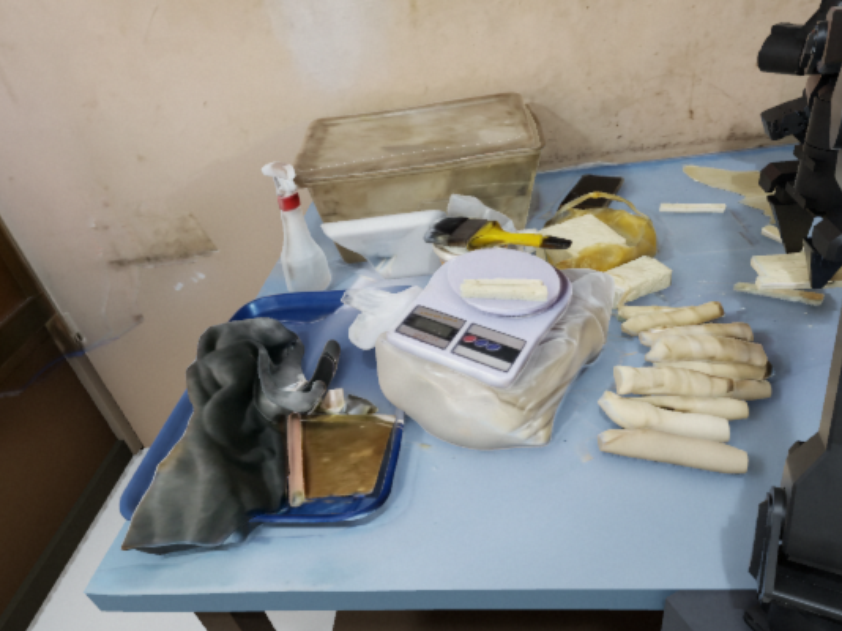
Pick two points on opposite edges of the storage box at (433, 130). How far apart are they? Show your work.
Real size ≈ 40.0 cm
Edge pixels: (295, 156), (526, 114)
Size in pixels = √((526 − 295)² + (156 − 114)²) = 235 px
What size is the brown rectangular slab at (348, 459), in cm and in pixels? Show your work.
Real size ≈ 10.7 cm
Edge pixels: (288, 459), (383, 459)
Size in pixels = 383 − 288 = 95 px
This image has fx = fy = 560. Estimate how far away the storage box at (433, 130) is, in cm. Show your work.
Depth = focal length × real size / size in pixels = 560 × 40.0 / 235 = 95.3 cm
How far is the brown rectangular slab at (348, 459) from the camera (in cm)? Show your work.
Depth = focal length × real size / size in pixels = 560 × 10.7 / 95 = 63.1 cm
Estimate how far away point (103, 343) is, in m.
1.58
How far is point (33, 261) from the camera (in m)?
1.44
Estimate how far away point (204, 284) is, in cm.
144.9
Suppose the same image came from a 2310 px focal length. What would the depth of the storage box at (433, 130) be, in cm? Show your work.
Depth = focal length × real size / size in pixels = 2310 × 40.0 / 235 = 393.2 cm
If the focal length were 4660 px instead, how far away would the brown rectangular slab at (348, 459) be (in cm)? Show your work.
Depth = focal length × real size / size in pixels = 4660 × 10.7 / 95 = 524.9 cm
